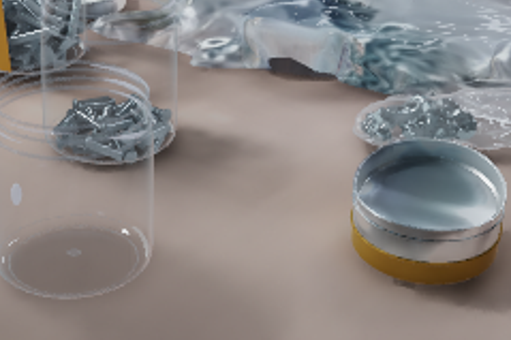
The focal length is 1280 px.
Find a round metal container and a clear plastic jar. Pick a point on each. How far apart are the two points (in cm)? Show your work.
Round metal container: pixel (443, 176), depth ≈ 71.5 cm
Clear plastic jar: pixel (50, 195), depth ≈ 60.9 cm
Difference in the image plane ≈ 19.6 cm
Depth difference = 71.5 - 60.9 = 10.6 cm
Straight-line distance = √(difference in the image plane² + depth difference²) = √(19.6² + 10.6²) = 22.3 cm
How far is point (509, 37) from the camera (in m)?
0.934
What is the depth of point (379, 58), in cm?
88.6
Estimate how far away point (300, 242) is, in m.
0.701
